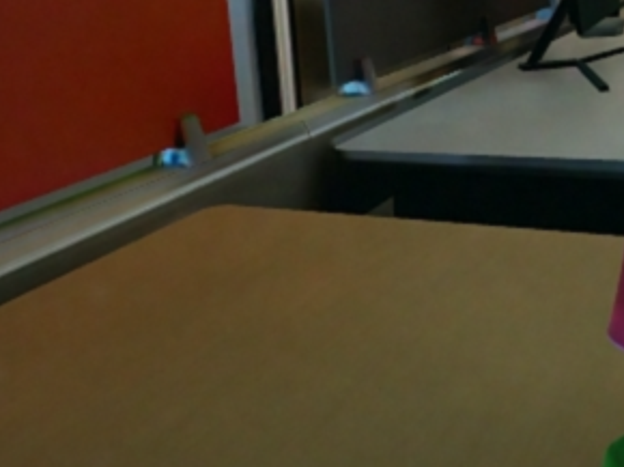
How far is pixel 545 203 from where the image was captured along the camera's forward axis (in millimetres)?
1541

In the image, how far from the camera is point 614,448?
1.329 ft

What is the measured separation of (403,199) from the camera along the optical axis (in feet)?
5.490

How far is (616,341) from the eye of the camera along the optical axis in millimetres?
401

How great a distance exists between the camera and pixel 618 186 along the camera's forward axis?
4.828ft
